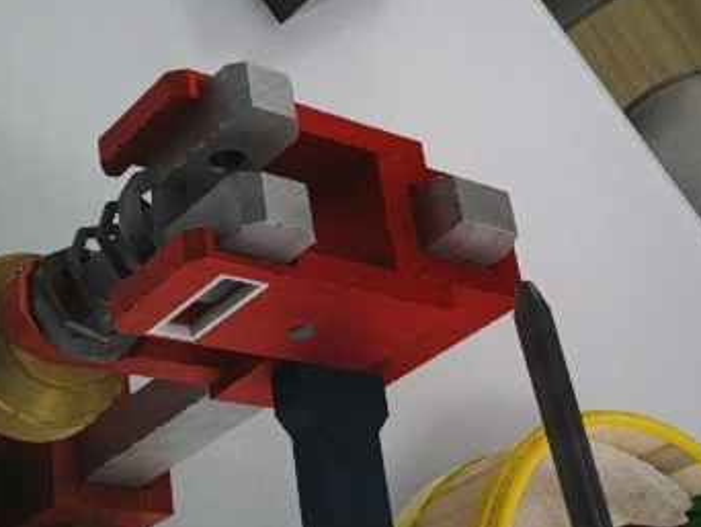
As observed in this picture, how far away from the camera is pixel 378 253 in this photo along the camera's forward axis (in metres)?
0.278

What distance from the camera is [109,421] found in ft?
1.209

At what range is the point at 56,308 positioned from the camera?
285mm

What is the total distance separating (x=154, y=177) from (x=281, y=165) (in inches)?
1.14

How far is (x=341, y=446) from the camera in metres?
0.300

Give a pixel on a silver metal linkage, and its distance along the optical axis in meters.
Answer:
[259, 204], 0.241 meters

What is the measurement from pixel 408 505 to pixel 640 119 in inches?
15.65

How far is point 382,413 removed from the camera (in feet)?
1.027

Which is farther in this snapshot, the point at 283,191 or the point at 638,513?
the point at 638,513

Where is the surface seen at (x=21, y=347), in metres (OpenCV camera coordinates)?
(-0.070, 0.018, 0.290)

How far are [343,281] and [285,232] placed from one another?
21mm

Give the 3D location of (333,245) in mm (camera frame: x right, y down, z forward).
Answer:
(-4, -4, 290)

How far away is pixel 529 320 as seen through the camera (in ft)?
0.676

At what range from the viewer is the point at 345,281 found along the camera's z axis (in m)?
0.261

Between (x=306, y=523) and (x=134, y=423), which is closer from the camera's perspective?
(x=306, y=523)

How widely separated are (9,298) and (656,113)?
60.6cm

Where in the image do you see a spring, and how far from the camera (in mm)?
(136, 187), 269 mm

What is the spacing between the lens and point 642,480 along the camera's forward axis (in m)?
0.556

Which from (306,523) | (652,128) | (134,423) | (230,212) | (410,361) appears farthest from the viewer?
(652,128)
